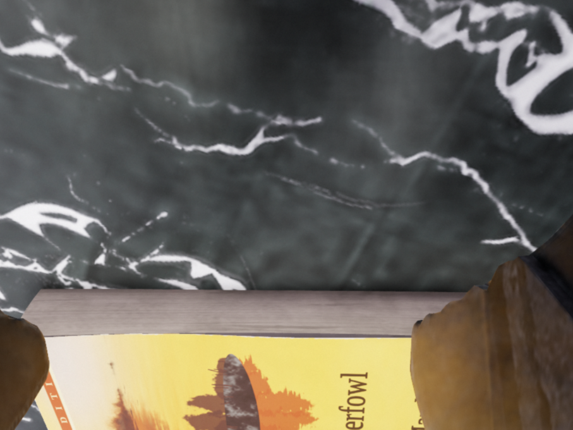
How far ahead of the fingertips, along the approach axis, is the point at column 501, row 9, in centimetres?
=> 4.3 centimetres
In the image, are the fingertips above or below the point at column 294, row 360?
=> above
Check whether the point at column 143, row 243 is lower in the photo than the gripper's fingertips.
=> no
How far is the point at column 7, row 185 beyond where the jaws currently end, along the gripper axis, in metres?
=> 0.056 metres
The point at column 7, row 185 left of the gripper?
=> yes
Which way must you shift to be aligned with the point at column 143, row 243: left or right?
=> left
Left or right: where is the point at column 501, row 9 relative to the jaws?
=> right
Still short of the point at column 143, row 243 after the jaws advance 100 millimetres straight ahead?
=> no
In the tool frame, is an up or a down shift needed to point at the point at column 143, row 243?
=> down
